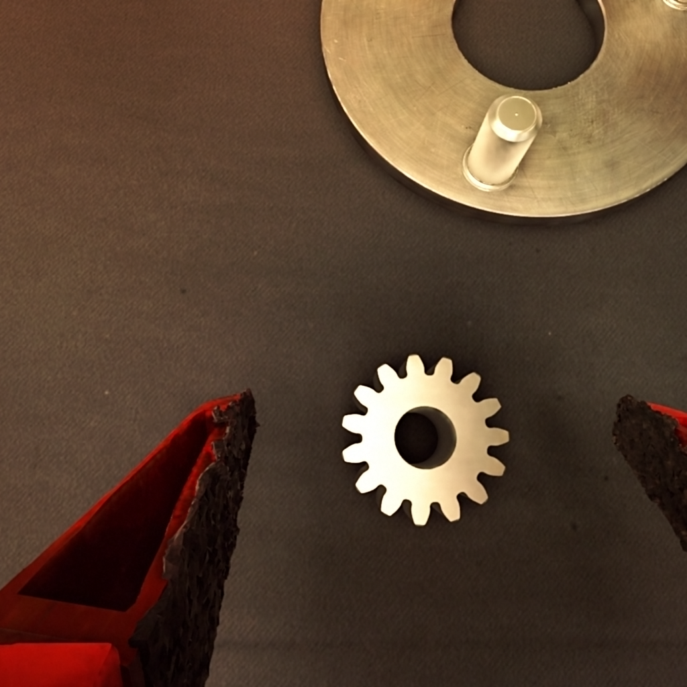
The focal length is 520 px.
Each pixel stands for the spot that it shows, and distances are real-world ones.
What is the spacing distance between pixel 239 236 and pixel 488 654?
143 millimetres

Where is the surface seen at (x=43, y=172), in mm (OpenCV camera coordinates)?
(-99, -56, 171)

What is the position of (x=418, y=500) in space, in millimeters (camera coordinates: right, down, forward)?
(18, 38, 127)

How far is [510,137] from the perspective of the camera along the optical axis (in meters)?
0.136

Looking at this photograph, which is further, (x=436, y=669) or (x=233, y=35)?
(x=233, y=35)

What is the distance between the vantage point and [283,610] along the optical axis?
14.6 centimetres

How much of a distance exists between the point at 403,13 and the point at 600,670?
208 mm

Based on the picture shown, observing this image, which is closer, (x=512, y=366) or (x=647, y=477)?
(x=647, y=477)

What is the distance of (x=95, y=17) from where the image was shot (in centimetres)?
18.2

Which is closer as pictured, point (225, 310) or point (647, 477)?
point (647, 477)

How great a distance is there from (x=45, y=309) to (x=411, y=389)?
11.7 centimetres

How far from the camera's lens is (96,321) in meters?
0.162

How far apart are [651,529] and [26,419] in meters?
0.187

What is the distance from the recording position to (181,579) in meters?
0.052

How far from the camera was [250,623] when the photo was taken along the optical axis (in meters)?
0.145

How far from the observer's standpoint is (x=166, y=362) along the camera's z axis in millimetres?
159

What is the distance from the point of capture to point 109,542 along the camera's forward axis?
0.062 m
